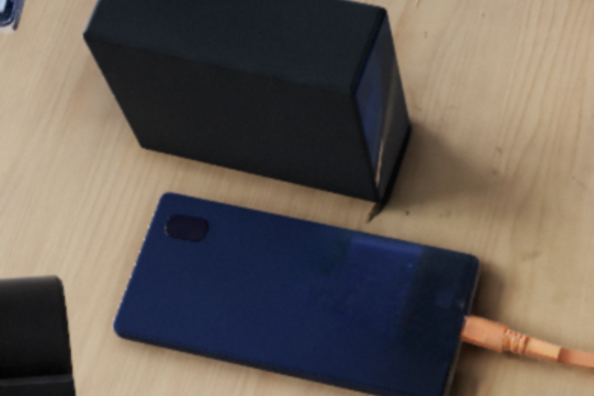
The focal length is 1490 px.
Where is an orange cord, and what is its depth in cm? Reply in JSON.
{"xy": [496, 339], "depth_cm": 64.3}
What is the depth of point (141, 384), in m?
0.654
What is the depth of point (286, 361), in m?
0.644
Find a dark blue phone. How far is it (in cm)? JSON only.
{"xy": [268, 275], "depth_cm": 66.2}
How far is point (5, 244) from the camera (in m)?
0.688
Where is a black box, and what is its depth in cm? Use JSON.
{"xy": [235, 80], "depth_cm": 61.9}
